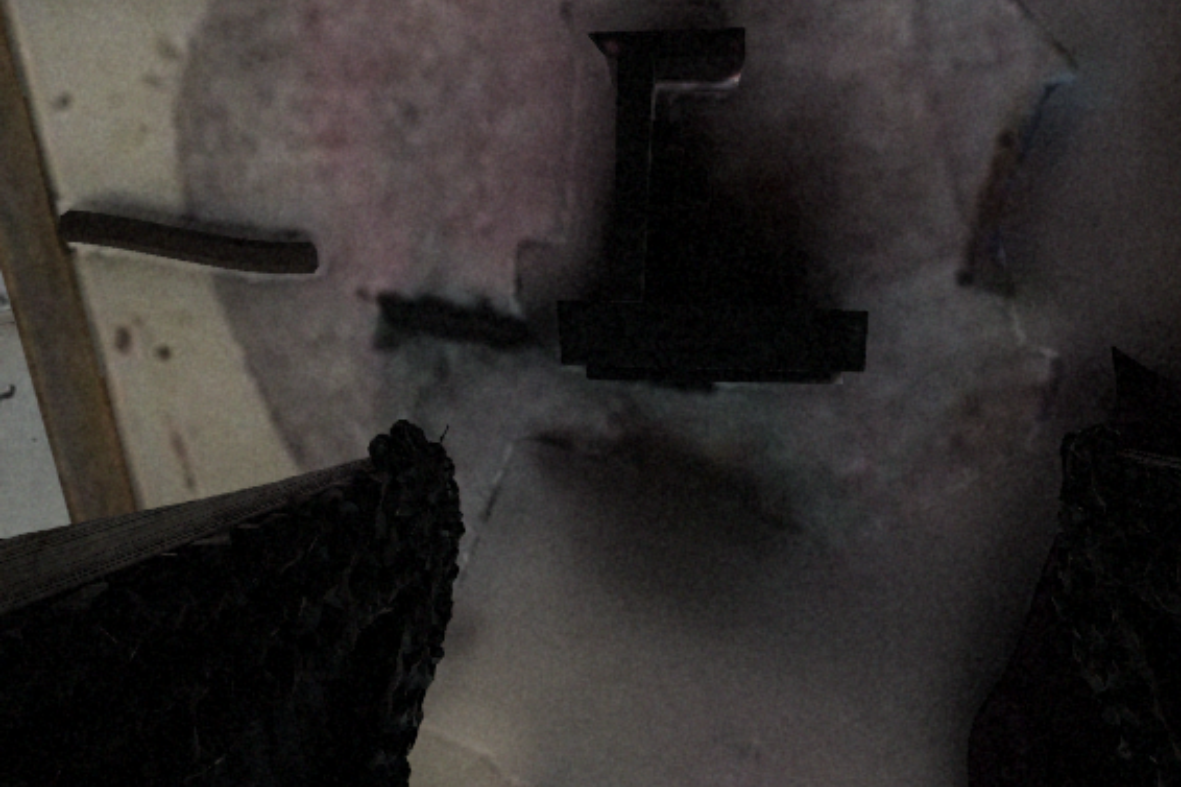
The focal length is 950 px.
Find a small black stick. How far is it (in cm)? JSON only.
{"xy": [215, 247], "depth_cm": 15.1}
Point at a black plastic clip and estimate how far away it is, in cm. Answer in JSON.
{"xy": [679, 339], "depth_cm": 13.9}
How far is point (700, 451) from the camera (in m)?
0.158
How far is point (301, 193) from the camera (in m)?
0.156
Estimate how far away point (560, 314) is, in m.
0.139
